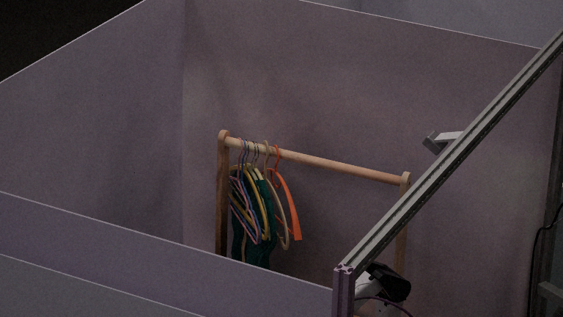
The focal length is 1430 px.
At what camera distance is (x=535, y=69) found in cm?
320.1

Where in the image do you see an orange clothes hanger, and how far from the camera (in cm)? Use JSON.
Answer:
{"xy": [293, 219], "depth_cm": 368.4}

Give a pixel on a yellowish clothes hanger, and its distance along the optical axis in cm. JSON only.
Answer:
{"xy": [258, 198], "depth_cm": 374.8}

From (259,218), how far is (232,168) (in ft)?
0.737

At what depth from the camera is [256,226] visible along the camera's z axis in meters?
3.759

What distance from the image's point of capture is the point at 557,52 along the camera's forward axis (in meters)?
3.342

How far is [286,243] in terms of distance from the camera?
144.60 inches

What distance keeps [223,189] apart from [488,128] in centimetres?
110.7

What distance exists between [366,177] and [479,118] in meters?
0.772

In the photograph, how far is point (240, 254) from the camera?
157.79 inches

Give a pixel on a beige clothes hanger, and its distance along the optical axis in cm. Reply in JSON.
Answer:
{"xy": [281, 239], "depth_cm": 372.6}

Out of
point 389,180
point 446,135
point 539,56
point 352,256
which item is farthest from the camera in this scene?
point 389,180

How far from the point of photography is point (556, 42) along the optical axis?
3.345 metres

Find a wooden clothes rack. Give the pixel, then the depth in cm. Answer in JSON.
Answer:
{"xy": [223, 161], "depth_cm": 385.7}

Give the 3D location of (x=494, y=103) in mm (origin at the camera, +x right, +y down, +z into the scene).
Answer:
(451, -116, 3029)

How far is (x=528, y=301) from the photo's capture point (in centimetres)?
375.2

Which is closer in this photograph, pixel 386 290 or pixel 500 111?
pixel 500 111

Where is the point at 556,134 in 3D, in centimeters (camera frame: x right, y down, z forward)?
(68.6, -6.0, 357.1)

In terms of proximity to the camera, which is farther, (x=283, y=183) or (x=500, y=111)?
(x=283, y=183)

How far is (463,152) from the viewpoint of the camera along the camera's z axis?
2.838m

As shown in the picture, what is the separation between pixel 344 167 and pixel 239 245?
0.457 metres
